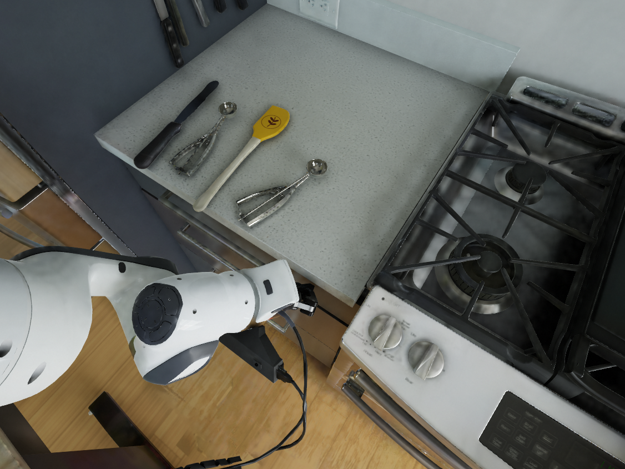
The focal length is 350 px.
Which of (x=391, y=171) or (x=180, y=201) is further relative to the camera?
(x=180, y=201)

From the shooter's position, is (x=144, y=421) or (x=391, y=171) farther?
(x=144, y=421)

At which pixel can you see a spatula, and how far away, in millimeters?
[263, 124], 766 millimeters

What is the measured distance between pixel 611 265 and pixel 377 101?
54.3 cm

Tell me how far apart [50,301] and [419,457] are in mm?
908

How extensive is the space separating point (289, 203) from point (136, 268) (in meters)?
0.312

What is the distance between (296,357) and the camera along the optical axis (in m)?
1.404

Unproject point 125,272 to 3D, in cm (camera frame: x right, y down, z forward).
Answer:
(-23.6, 4.7, 43.3)

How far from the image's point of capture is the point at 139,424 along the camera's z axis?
127.2cm

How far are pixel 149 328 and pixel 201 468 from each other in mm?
275

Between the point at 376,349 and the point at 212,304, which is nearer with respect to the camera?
the point at 212,304

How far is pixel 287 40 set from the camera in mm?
931

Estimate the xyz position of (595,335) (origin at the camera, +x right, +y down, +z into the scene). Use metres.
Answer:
(0.397, 0.142, 0.506)

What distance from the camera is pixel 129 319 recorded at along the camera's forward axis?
457 millimetres

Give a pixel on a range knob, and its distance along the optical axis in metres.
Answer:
(386, 333), 0.518 metres

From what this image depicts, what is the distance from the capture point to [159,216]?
3.571ft

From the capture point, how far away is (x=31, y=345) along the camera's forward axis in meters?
0.236

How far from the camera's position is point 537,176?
0.715 meters

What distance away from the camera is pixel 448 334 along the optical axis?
0.534 metres
